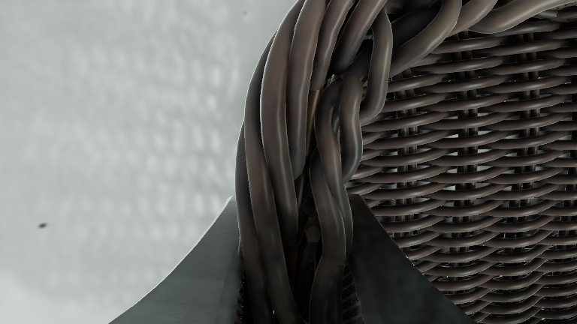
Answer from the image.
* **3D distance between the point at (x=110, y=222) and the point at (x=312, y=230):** 11.7 centimetres
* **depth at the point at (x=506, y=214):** 20.6 centimetres
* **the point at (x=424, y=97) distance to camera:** 18.6 centimetres
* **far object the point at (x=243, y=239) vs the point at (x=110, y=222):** the point at (x=110, y=222)
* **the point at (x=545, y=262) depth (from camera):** 22.8 centimetres
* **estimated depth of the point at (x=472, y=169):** 19.9 centimetres
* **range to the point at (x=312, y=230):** 9.2 centimetres
